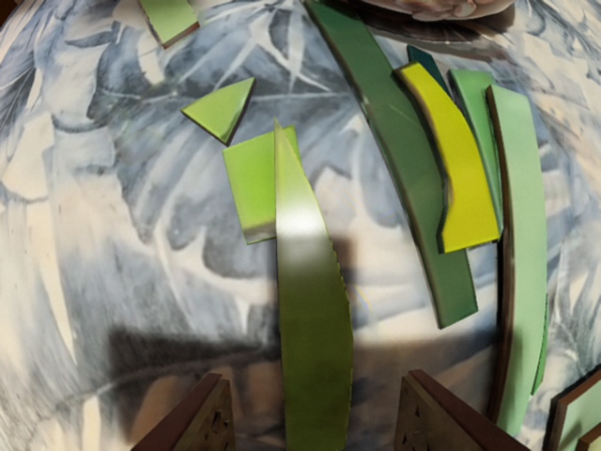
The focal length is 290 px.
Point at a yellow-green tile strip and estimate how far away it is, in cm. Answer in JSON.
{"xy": [464, 220], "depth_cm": 8.7}
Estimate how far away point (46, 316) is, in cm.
9.1
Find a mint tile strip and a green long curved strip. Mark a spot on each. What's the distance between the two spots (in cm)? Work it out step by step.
Mint tile strip: at (516, 124), depth ≈ 9.1 cm
Green long curved strip: at (311, 285), depth ≈ 8.5 cm
Offset in the image plane ≈ 10.4 cm
Depth offset = 9.1 - 8.5 = 0.6 cm
Total distance = sqrt(offset in the image plane^2 + depth offset^2) = sqrt(10.4^2 + 0.6^2) = 10.4 cm
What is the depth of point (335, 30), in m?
0.105
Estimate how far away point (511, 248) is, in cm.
8.5
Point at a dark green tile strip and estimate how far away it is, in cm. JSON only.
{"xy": [344, 29], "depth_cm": 10.5}
